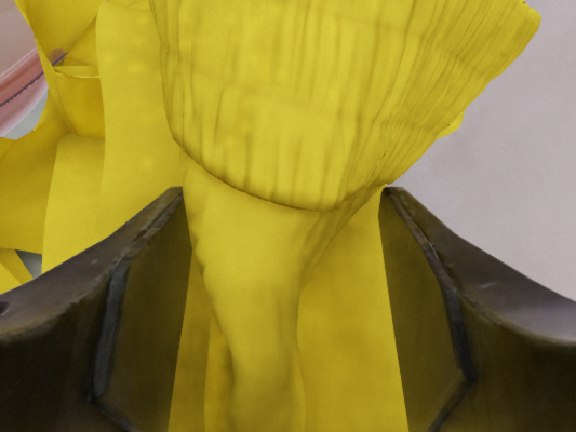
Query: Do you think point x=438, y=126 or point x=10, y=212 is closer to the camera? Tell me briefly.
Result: Point x=438, y=126 sits closer.
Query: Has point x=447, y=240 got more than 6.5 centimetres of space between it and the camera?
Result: Yes.
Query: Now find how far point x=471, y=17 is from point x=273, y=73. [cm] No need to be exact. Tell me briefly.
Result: My estimate is 4 centimetres.
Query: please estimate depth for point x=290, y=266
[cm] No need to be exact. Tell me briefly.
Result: Depth: 12 centimetres.
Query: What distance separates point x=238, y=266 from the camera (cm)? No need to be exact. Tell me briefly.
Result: About 11 centimetres.
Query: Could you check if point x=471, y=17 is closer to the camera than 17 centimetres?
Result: Yes.
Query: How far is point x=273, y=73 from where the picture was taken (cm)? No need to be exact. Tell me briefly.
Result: Depth: 11 centimetres.
